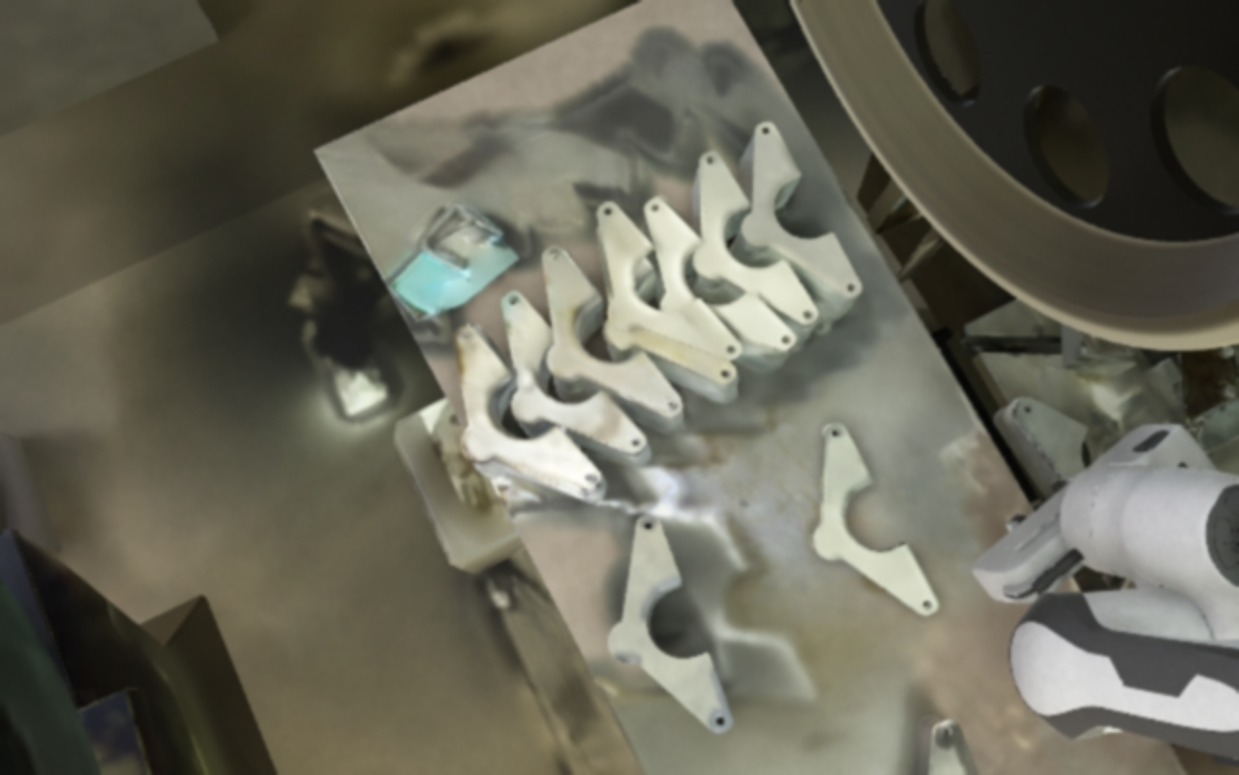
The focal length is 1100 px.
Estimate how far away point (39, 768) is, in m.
0.85
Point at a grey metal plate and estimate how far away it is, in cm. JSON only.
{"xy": [1063, 452], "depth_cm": 104.8}
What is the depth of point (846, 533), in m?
1.06
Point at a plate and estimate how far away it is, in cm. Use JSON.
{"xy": [680, 297], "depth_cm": 106.0}
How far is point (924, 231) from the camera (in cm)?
133.8
